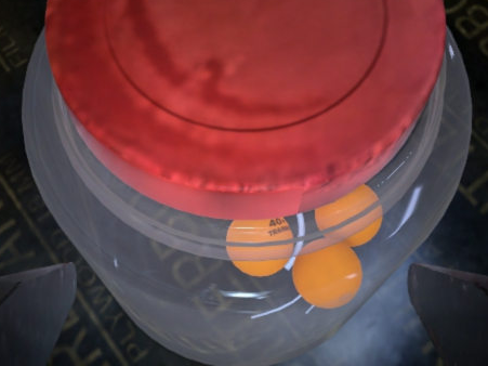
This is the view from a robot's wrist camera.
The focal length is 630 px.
What is the depth gap between the gripper fingertips and the point at [179, 197], along the approach direction only? Round it. Roughly 2 inches.
What move in the gripper's own frame would carry the fingertips to the point at [324, 81]? Round it. Right: 1 inch, up: 2 inches and forward: 2 inches.
Give me the fingertip distance to the point at [332, 68]. Round it. Roughly 3 inches.
